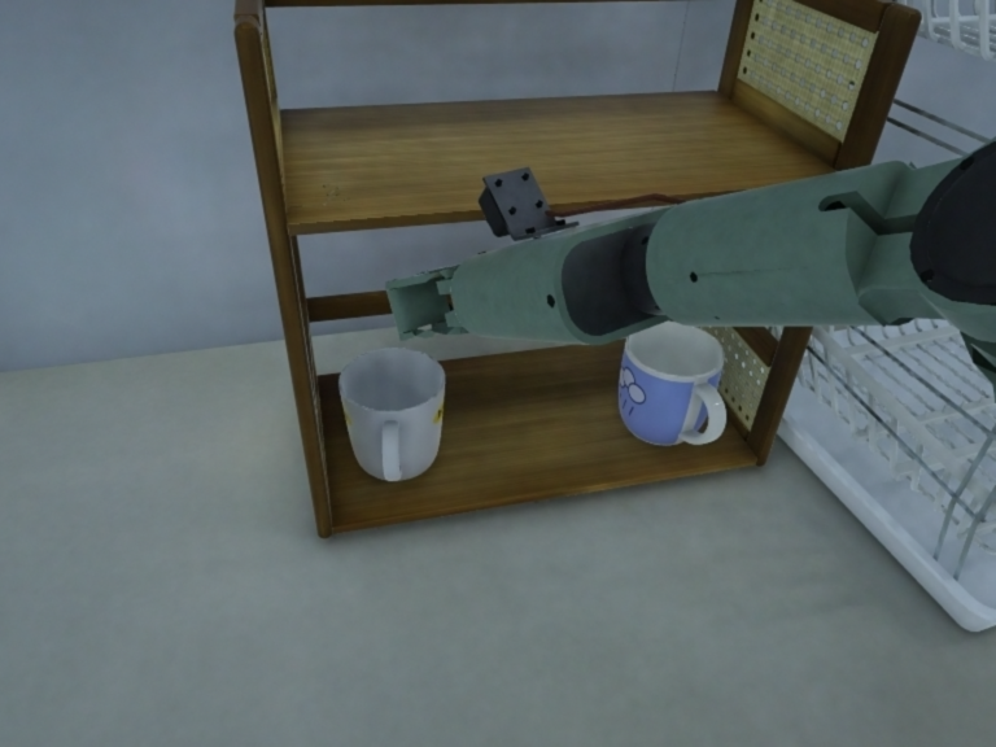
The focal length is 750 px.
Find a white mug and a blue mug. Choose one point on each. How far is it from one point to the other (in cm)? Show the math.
White mug: pixel (403, 401), depth ≈ 66.0 cm
Blue mug: pixel (655, 385), depth ≈ 62.7 cm
Offset in the image plane ≈ 21.4 cm
Depth offset = 66.0 − 62.7 = 3.3 cm
Total distance = √(offset in the image plane² + depth offset²) = √(21.4² + 3.3²) = 21.7 cm
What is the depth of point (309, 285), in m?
0.781
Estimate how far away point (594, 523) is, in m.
0.619
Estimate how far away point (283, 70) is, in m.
0.651
